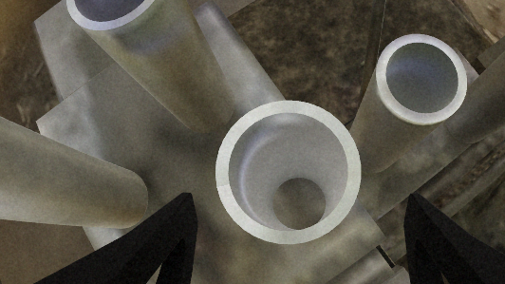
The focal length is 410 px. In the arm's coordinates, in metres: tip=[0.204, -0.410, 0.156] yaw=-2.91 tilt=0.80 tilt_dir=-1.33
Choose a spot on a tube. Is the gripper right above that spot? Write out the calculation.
Tube: at (62, 182)
Where the gripper would land: (304, 220)
Gap right in the picture ≈ -0.116 m
Gap up in the picture ≈ 0.009 m
Picture right, in the arm's axes = (cos(yaw), sin(yaw)) = (cos(-2.91), sin(-2.91)) = (-0.973, -0.230)
Picture up, in the arm's axes = (-sin(yaw), cos(yaw)) = (0.230, -0.973)
Move = gap right × picture right + gap up × picture up = -0.116 × (-0.973, -0.230) + 0.009 × (0.230, -0.973) = (0.115, 0.018) m
New position = tip + move = (0.204, -0.410) + (0.115, 0.018) = (0.319, -0.392) m
Length of the move = √(0.115² + 0.018²) = 0.116 m
Lined up (within 0.02 m)? 0.116 ≥ 0.02, so no
